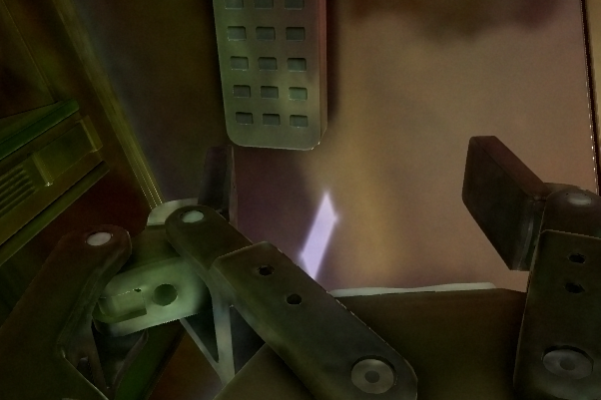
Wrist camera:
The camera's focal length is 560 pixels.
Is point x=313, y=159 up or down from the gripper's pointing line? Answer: To aim directly at point x=313, y=159, the end effector must shift, in its own frame, down.
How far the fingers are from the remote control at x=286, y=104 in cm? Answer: Something like 8.8 centimetres.
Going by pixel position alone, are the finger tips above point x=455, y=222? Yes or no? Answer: Yes.
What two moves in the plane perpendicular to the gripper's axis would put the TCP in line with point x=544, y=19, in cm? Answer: In the gripper's frame, pointing the fingers straight at point x=544, y=19 calls for a shift of 9.0 centimetres right and 2.8 centimetres up.
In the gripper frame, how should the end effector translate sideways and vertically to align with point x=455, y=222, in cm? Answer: Move the gripper 7.2 centimetres right and 7.3 centimetres down.
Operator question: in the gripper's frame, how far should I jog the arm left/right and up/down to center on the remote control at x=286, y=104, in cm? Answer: Move 1.4 centimetres left and 1.1 centimetres down.
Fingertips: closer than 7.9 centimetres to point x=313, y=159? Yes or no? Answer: No
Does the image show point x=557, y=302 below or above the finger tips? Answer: In the image, point x=557, y=302 is below the finger tips.
